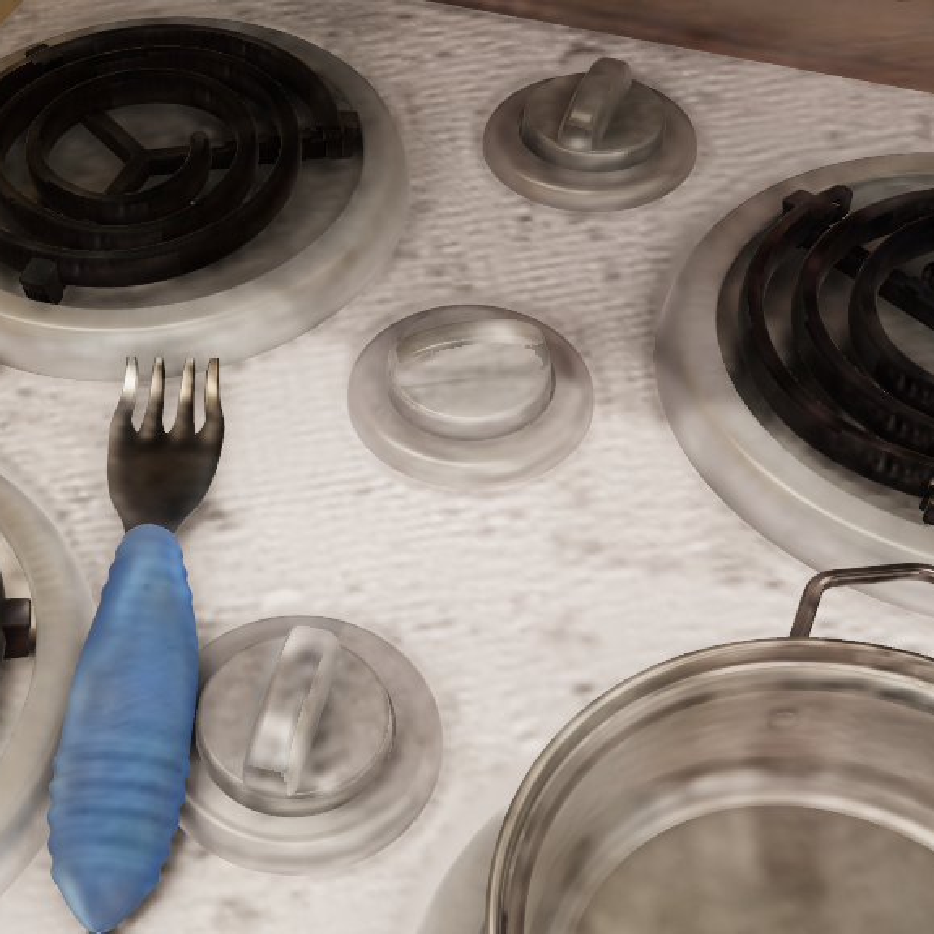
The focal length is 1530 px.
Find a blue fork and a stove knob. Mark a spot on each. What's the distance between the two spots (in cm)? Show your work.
Blue fork: pixel (153, 654), depth ≈ 27.7 cm
Stove knob: pixel (464, 354), depth ≈ 32.3 cm
Gap in the image plane ≈ 8.6 cm
Depth gap = 32.3 - 27.7 = 4.6 cm
Total distance = √(gap in the image plane² + depth gap²) = √(8.6² + 4.6²) = 9.8 cm
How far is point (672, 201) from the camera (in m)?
0.378
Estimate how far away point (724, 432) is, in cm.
31.2
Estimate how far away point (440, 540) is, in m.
0.313
